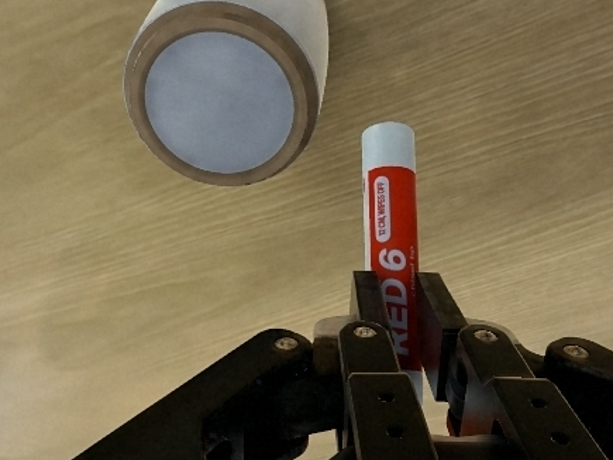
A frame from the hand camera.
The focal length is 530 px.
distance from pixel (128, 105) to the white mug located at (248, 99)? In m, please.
~0.050 m
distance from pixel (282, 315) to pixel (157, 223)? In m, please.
~0.130 m
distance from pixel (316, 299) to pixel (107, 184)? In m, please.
~0.184 m
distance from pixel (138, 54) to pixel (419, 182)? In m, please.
~0.223 m
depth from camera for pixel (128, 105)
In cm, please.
Roughly 21.6 cm from the viewpoint.
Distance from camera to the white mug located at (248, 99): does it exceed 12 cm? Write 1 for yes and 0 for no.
1
